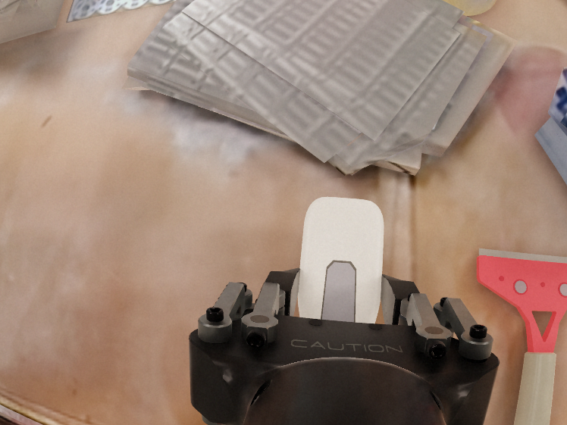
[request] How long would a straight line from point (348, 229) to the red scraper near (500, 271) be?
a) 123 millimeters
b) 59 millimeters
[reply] a
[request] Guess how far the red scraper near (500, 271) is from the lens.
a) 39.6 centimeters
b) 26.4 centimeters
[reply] b
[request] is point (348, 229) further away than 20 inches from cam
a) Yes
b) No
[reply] b
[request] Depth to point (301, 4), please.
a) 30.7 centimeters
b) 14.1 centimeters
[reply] a
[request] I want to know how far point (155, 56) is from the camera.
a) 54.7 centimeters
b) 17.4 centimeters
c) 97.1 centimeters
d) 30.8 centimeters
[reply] d
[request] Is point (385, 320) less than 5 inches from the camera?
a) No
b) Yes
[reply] a
